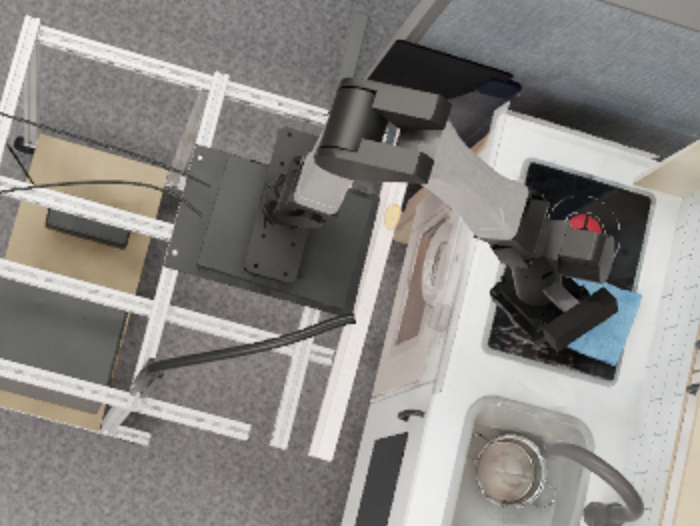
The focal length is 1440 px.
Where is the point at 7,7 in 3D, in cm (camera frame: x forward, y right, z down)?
(253.3, -60.2, -44.8)

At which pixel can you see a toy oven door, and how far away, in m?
[407, 357], 2.160 m

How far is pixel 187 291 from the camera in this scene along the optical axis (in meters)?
2.511

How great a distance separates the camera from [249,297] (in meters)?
2.533

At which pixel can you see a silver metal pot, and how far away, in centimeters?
[503, 469], 197.7 centimeters

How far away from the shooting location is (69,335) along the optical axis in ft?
6.914

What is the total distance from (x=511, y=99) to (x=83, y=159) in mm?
736

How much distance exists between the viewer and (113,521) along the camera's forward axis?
241.3 centimetres

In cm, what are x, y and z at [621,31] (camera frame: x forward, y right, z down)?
(185.8, 33.9, -29.0)

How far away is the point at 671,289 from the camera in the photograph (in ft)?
6.493

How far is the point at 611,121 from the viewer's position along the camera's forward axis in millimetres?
2162

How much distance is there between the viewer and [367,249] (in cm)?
192.0

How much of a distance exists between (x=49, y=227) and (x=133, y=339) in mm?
251

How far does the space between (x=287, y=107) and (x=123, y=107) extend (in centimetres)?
66.6

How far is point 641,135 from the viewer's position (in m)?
2.188
